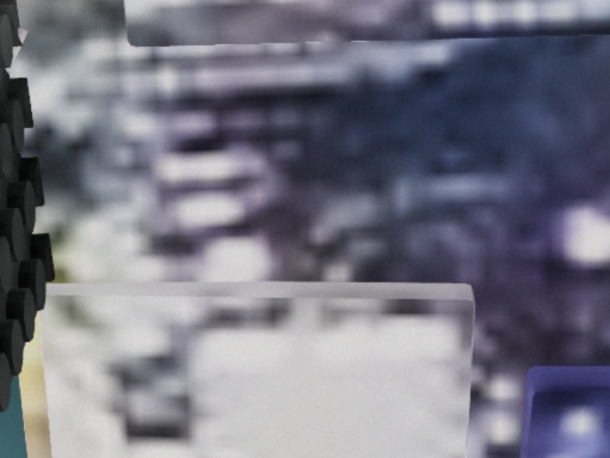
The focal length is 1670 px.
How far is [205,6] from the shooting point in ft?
0.316

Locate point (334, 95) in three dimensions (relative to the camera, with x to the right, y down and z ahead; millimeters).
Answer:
(2, -8, 101)

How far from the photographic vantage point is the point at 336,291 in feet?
0.344

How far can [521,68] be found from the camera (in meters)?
0.100

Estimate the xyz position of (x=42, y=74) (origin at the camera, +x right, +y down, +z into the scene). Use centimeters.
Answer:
(-1.6, -0.9, 10.1)

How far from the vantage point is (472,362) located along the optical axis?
10.8 centimetres

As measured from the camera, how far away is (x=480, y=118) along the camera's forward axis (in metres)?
0.101

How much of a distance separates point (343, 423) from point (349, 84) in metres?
0.022

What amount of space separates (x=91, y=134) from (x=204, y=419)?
0.79 inches

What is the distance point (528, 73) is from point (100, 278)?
0.098 feet

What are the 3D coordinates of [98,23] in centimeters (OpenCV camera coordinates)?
(-1.2, -1.2, 9.9)

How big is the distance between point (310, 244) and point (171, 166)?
10 millimetres

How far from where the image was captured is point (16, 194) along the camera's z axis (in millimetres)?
99

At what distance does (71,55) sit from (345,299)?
2.2cm

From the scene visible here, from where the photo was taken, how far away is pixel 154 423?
4.27 inches

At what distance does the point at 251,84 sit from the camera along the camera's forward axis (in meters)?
0.101

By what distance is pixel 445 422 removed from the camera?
0.107 metres
